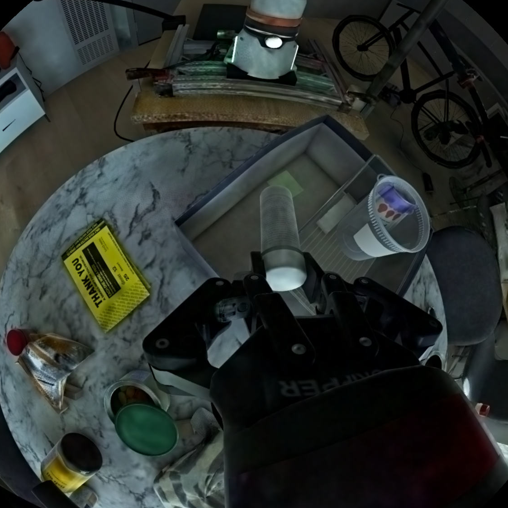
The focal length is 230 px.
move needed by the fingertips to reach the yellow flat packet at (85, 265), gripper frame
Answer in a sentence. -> Head 28.1 centimeters to the left, 6.9 centimeters down and 15.1 centimeters forward.
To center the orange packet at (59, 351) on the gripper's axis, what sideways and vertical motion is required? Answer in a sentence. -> Move the gripper 29.1 centimeters to the left and 14.4 centimeters down.
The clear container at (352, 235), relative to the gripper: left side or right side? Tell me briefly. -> Should be right.
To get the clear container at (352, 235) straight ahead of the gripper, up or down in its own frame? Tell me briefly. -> Move the gripper down.
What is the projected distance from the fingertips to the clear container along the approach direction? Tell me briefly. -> 15.9 centimeters ahead.
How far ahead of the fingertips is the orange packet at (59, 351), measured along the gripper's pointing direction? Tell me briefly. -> About 2.7 centimeters, forward only.
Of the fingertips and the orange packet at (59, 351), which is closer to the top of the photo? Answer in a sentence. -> The fingertips are closer to the top edge than the orange packet at (59, 351).
